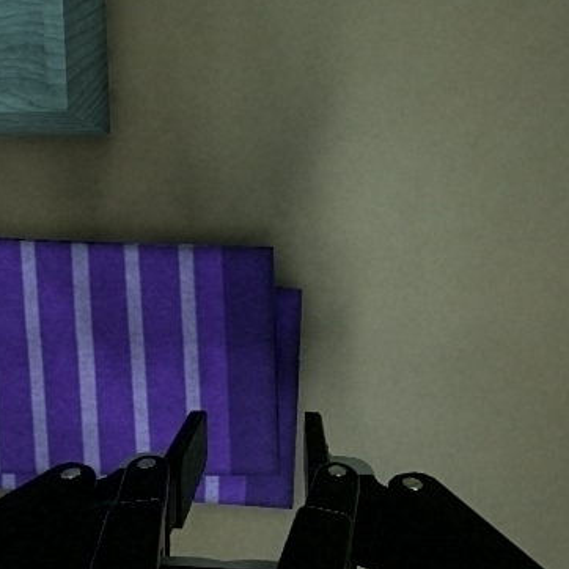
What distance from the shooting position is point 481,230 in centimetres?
20.1

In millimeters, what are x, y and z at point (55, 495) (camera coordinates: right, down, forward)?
(-56, 51, 101)

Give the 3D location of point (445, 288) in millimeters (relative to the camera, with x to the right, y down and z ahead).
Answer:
(77, 1, 205)

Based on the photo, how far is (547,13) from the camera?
0.619 ft

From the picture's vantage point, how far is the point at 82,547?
0.105 metres

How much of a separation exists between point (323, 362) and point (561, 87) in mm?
169

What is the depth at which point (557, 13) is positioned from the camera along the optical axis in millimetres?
189

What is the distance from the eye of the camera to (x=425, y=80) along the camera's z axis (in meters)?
0.193

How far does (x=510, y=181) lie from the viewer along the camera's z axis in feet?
0.650

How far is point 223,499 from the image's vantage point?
0.703ft

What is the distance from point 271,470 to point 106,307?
0.372 feet

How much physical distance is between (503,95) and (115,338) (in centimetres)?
21.6

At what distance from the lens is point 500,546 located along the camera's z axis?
87 millimetres

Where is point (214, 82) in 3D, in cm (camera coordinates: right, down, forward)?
(-3.4, -9.7, 19.4)

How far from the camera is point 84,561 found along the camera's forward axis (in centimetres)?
10.6

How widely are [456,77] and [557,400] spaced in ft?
0.533

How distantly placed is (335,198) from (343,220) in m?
0.011

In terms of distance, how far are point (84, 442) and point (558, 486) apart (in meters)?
0.238
